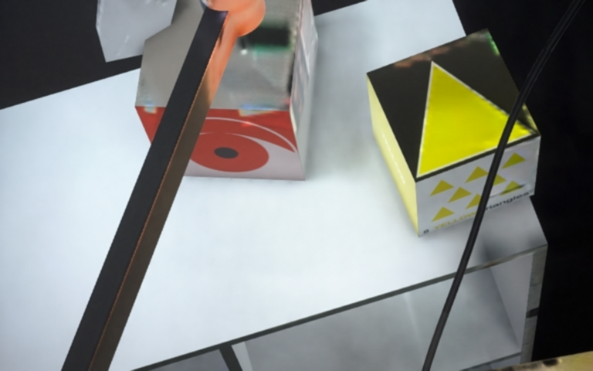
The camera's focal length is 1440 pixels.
Q1. I need to know: is the surface at (512, 144) nearer the camera than the surface at (193, 43) is? Write 1 for yes and 0 for no.
A1. 0

Q2. The surface at (575, 72) and the surface at (174, 183): which one is nearer to the camera? Tell me briefly.
A2. the surface at (174, 183)

Q3. Checking: how far is the surface at (491, 117) from my camera right now? Tell me briefly.
A3. Roughly 4.0 feet from the viewpoint.

Q4. Would you say the surface at (565, 338) sits under 3 feet away from the camera? Write 1 for yes and 0 for no.
A4. 0

Q5. how far away is the surface at (547, 86) from the camera in this shot
Tell me briefly.
A5. Maybe 6.7 feet.

